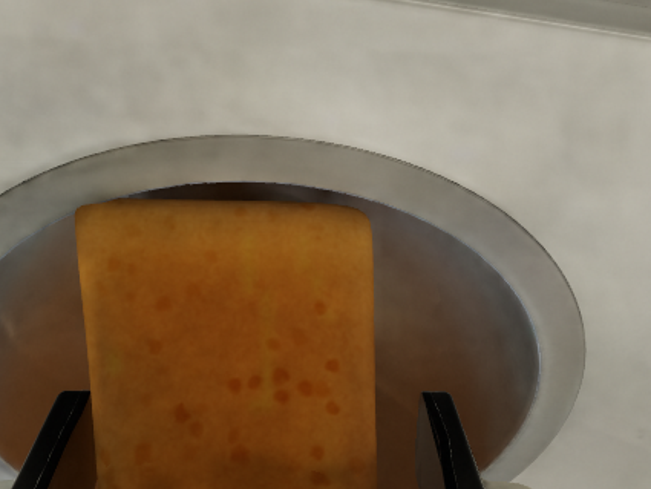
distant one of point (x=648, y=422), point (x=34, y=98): Point (x=648, y=422)
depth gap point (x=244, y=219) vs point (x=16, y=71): 0.8 inches
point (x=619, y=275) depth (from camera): 6.7 inches
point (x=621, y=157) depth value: 5.8 inches
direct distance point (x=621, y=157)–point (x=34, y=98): 4.2 inches
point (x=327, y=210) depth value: 6.1 inches
